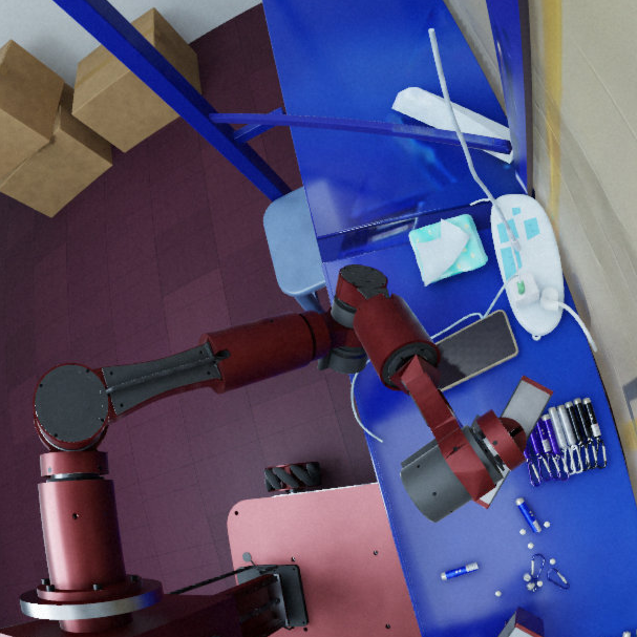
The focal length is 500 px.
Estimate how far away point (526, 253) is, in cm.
78.9
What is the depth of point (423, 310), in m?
0.848
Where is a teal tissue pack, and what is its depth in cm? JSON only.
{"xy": [462, 240], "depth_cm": 78.5}
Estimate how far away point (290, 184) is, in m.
1.828
